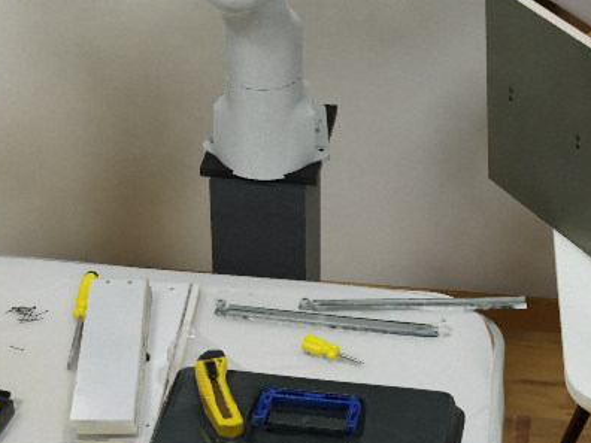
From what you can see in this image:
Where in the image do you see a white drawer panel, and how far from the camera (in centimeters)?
[112,299], 276.7 centimeters

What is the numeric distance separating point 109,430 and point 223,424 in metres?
0.235

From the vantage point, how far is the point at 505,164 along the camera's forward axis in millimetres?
2890

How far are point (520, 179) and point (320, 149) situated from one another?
0.987 feet

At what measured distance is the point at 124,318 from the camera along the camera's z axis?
2731 millimetres

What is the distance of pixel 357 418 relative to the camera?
2.432 metres

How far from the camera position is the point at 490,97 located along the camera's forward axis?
9.371 ft

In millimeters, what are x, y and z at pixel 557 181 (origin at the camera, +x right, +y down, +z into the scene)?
(357, -55, 2782)

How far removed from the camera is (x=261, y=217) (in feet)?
9.679

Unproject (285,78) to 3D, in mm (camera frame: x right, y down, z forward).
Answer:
(-14, -201, 2848)

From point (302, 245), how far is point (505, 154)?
1.071 ft

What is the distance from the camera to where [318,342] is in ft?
8.954

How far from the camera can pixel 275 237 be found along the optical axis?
296.7 cm

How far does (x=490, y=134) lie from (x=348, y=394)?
0.585m

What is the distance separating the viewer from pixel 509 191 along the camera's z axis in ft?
9.536
